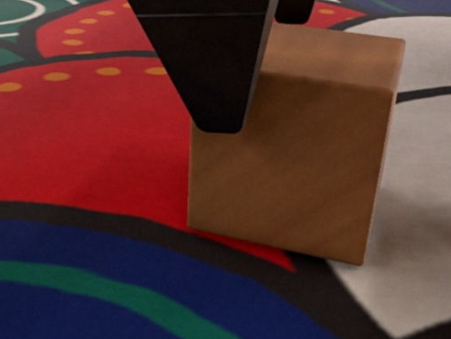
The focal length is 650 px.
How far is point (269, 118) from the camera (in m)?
0.16
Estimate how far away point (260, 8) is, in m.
0.12
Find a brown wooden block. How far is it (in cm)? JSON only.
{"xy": [275, 182], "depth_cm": 17.0}
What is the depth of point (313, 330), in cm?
15.0
